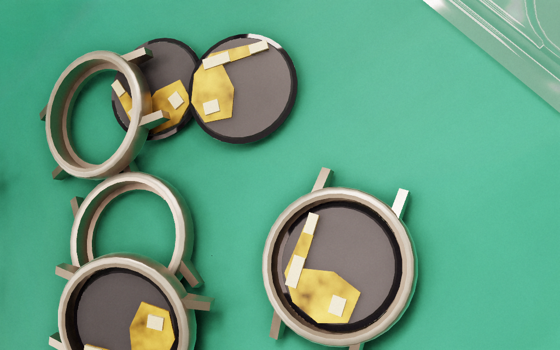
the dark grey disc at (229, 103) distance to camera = 187 mm
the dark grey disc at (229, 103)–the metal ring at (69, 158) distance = 64 mm
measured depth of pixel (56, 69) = 223 mm
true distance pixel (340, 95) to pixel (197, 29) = 58 mm
